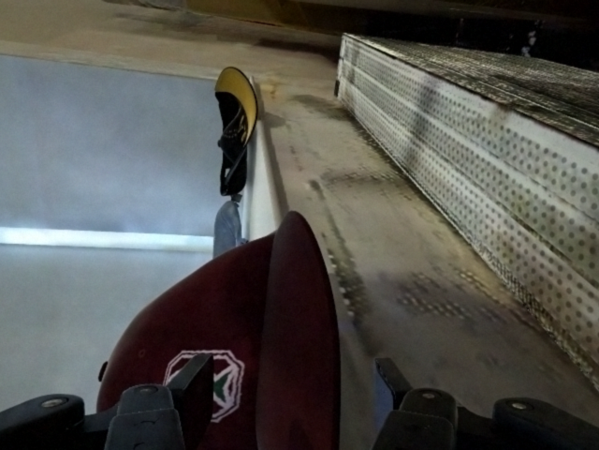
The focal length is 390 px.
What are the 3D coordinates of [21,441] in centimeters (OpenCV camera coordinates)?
(-5.4, 4.2, 7.6)

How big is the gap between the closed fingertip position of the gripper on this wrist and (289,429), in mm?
31

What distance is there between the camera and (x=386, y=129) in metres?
0.54

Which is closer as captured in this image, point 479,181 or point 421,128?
point 479,181

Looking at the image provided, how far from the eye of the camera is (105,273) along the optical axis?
91.4 centimetres

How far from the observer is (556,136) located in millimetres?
258

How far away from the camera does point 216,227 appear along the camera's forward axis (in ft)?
2.41

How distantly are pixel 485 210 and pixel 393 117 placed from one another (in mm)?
230

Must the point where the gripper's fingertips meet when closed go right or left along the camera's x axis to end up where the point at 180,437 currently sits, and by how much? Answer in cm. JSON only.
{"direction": "left", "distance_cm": 1.7}

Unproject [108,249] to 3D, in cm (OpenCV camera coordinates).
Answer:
(-48.9, 6.3, 100.1)

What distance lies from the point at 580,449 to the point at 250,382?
15.4 centimetres

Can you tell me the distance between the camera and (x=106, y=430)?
0.09m

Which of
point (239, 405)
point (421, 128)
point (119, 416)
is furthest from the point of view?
point (421, 128)

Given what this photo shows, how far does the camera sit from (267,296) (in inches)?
8.35

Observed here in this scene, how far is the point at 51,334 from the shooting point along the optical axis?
724 mm

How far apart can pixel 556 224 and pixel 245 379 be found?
0.22 m

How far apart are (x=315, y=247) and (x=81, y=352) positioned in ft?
2.27

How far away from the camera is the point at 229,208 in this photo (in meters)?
0.71

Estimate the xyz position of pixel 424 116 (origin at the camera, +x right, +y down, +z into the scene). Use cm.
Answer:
(13.8, -12.0, 43.3)

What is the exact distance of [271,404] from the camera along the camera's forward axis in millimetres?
176

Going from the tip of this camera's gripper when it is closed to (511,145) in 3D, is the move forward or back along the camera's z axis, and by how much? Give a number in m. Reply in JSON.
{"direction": "forward", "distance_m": 0.158}

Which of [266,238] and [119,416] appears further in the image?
[266,238]

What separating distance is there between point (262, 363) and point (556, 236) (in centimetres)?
20.6

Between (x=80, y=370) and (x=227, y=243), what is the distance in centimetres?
32.1

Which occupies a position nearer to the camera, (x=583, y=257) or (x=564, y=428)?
(x=564, y=428)

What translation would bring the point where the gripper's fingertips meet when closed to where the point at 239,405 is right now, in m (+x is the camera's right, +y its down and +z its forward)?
(-0.028, 0.034, 0.056)

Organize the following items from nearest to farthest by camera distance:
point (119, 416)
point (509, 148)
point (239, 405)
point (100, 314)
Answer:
point (119, 416) < point (239, 405) < point (509, 148) < point (100, 314)
